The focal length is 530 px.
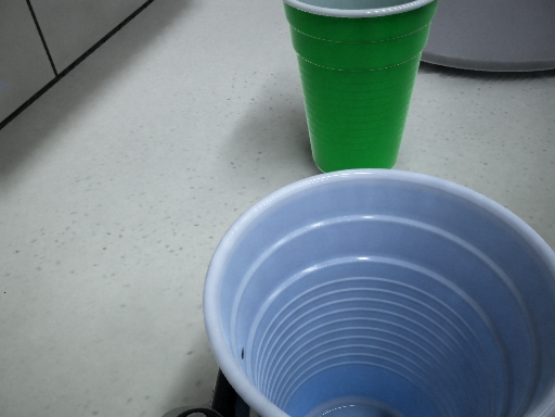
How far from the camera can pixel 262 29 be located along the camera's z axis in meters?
0.522

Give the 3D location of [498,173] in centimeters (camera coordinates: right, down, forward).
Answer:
(13.9, -2.2, 33.8)

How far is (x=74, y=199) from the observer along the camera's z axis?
35.0 cm

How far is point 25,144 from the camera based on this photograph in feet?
1.320

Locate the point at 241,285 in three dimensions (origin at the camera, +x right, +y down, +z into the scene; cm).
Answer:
(-1.0, 2.2, 15.4)

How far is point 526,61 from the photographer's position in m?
0.404

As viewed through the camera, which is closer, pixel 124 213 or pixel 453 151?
pixel 124 213

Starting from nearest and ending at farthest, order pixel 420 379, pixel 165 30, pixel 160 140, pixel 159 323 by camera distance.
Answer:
pixel 420 379
pixel 159 323
pixel 160 140
pixel 165 30

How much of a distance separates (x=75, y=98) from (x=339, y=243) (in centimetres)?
34.7

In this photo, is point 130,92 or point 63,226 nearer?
point 63,226

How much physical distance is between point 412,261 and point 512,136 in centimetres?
22.9

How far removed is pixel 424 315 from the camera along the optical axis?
0.612ft

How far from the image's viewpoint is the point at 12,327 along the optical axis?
277 mm

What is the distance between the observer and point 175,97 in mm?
439

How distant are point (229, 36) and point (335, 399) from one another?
1.270 feet

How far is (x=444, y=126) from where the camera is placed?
38.0 centimetres

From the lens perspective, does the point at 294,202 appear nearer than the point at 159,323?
Yes

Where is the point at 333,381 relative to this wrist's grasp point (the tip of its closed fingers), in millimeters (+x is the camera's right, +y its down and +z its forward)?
(-6, 27, 51)

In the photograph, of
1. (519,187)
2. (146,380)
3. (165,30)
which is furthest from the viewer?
(165,30)

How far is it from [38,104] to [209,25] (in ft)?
0.618

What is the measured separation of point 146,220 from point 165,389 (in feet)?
0.384

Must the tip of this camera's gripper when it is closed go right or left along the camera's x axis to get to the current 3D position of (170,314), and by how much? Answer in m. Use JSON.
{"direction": "left", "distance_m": 0.084}

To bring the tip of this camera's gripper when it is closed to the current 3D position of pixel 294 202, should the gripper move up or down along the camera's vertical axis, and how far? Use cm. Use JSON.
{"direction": "up", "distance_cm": 4.6}

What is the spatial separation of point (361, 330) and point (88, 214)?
0.207 m

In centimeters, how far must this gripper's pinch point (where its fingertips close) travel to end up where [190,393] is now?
10.7

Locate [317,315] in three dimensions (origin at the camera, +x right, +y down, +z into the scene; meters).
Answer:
(0.014, 0.039, 0.194)

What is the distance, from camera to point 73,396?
0.803ft
